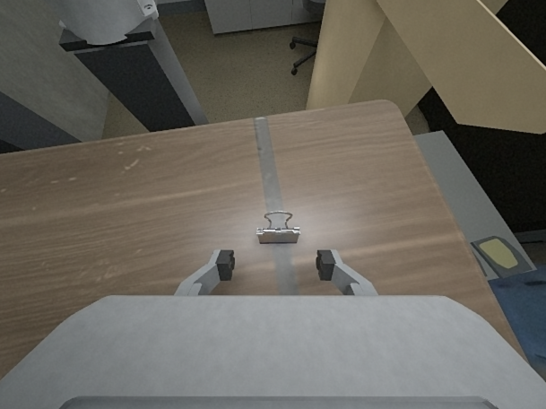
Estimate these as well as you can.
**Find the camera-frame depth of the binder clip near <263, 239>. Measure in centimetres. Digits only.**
19.0

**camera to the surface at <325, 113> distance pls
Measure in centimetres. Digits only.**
26.8

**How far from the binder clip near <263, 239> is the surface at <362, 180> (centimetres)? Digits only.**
15.4

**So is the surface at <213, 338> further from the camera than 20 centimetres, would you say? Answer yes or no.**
No

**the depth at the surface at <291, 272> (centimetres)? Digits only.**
19.4

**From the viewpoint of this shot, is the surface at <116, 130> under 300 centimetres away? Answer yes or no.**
Yes

